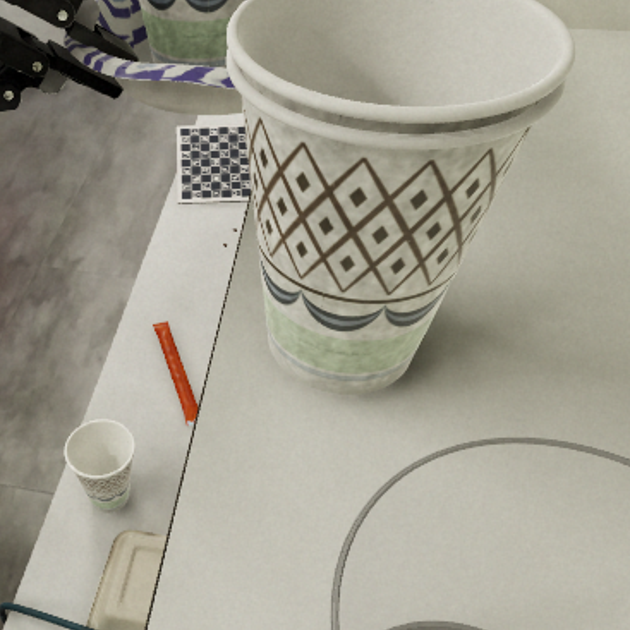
Point column 230, row 363: less than 14 centimetres from camera? Reply YES or NO.
NO

How far apart are the clear container near column 560, row 594 and the white patterned paper cup near column 335, row 220 in real space, point to point? Report lengths in cm. A rough figure will do. Say it as you would aloud.
eleven centimetres

I need to know which of point column 611, row 292 and the white patterned paper cup near column 335, row 220 is farther from the camera.
point column 611, row 292

Distance between point column 230, row 363 and point column 457, row 91 please
Report lengths in cm. A rough figure will do. Say it as you would aloud.
twelve centimetres

distance from camera to point column 311, row 139? Report lengths in cm. A rough figure will do. Say it as you would aloud.
eighteen centimetres

Judging from the image, how far is point column 356, row 88 from point column 611, row 292? Report lengths in cm. A rough figure will do. Say it as you would aloud.
fourteen centimetres

